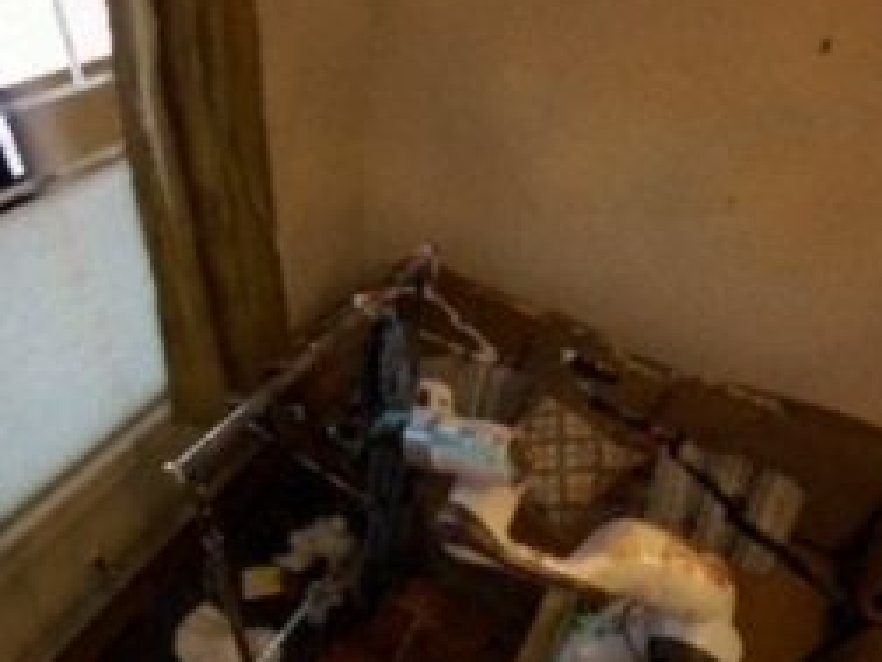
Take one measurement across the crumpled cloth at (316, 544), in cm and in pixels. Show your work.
True size ≈ 22.6 cm
Opposite edges: (295, 570), (339, 518)
Size in pixels = √((339 − 295)² + (570 − 518)²) = 68 px
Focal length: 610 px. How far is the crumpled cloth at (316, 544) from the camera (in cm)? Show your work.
Distance = focal length × true size / size in pixels = 610 × 22.6 / 68 = 202.7 cm
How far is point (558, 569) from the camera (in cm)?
86.3
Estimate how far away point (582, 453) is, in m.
2.183
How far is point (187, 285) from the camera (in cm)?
176.5
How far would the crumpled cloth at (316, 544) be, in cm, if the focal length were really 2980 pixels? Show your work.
Distance = focal length × true size / size in pixels = 2980 × 22.6 / 68 = 990.4 cm
